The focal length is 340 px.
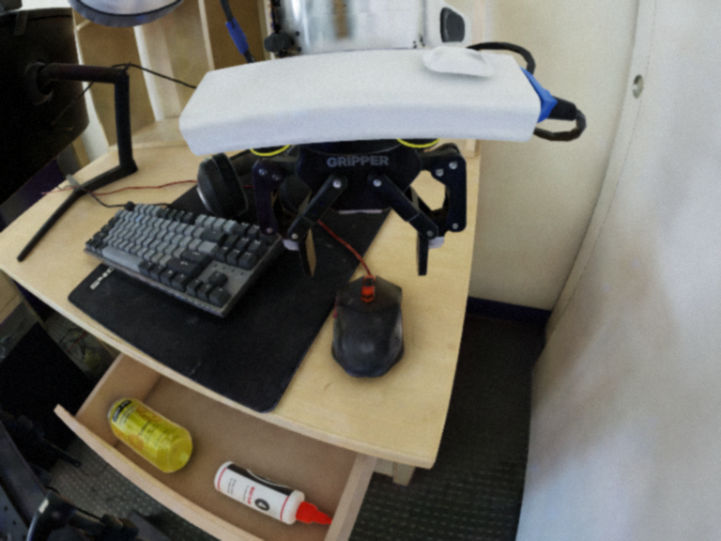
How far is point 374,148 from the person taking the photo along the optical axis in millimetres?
180

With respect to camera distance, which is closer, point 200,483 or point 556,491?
point 200,483

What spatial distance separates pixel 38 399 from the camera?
760mm

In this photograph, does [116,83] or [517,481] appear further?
[517,481]

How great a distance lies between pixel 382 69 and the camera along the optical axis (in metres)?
0.11

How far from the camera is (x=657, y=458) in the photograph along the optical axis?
0.966 feet

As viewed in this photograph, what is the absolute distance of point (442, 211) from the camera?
0.809ft

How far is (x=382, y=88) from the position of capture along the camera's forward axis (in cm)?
10.3

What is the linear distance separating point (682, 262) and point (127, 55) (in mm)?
1641

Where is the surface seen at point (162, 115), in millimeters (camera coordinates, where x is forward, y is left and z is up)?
(1143, 802, 627)

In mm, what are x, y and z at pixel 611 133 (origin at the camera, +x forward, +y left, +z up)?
(715, -686, 373)

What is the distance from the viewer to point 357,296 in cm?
32.5

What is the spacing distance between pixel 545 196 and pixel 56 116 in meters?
1.40

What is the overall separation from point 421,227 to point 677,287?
44.0 cm

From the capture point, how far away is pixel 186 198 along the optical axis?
0.58 meters

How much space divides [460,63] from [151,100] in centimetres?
147.7

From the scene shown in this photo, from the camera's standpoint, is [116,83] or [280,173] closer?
[280,173]

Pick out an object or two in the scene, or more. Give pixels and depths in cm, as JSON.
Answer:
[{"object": "black computer mouse", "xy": [360, 347], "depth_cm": 28.8}, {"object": "white bottle", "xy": [244, 479], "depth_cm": 32.4}, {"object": "yellow can", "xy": [150, 433], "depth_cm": 33.7}]
